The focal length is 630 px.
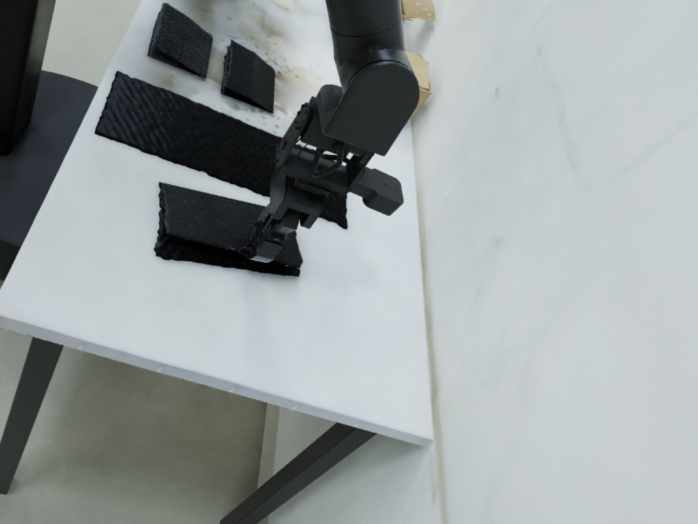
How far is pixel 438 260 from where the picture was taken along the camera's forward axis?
1.090m

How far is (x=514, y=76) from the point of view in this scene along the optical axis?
3.505 ft

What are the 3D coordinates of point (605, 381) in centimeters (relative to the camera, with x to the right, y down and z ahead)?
(27.4, 12.7, 67.2)

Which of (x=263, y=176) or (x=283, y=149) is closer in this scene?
(x=283, y=149)

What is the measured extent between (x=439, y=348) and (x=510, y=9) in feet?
2.126

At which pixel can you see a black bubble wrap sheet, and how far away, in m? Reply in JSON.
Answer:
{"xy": [188, 40], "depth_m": 1.145}

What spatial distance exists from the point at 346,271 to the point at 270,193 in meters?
0.252

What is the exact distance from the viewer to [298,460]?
3.739 ft

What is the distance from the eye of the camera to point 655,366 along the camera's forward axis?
2.043 feet

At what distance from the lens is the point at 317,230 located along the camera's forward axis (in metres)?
1.053

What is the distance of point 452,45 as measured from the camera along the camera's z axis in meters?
1.360

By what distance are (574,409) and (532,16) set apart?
27.77 inches

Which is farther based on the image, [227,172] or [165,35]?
[165,35]

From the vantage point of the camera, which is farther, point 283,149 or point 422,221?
point 422,221

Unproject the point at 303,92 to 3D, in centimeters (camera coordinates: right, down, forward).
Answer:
(-9.2, -34.2, 127.0)

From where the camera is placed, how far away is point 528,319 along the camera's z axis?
2.693 ft

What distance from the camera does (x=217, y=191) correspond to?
99.0 cm

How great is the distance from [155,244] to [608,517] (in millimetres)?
643
